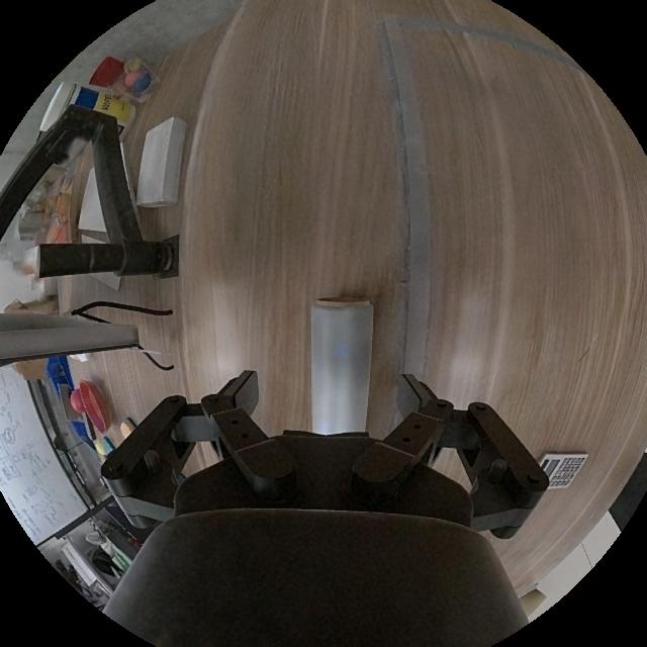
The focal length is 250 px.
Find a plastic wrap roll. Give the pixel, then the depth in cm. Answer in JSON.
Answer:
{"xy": [343, 345], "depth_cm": 17.0}

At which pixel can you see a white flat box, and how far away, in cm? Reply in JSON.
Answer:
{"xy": [163, 191], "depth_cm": 26.0}

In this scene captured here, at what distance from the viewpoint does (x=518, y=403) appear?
18.1 cm

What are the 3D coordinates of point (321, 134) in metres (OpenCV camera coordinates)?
(-0.001, -0.176, 0.189)

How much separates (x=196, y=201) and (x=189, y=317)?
0.136 metres

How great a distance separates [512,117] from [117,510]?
103.5cm

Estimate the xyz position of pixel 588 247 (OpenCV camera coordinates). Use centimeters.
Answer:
(25.3, -7.3, 13.4)

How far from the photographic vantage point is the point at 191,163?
0.760 feet

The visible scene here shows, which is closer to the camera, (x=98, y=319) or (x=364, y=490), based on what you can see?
(x=364, y=490)

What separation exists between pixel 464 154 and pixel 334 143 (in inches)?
4.63

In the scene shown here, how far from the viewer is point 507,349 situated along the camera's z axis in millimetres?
178

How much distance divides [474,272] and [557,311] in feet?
0.315

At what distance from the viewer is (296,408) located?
9.64 inches

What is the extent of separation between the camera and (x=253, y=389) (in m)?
0.137

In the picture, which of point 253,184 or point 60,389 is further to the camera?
point 60,389

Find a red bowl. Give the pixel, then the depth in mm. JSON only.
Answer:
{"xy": [97, 409], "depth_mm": 486}

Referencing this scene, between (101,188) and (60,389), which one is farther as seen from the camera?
(60,389)

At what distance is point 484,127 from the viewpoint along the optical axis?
0.477 feet

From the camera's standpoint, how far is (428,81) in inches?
5.81

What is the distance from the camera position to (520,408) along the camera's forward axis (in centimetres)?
18.1
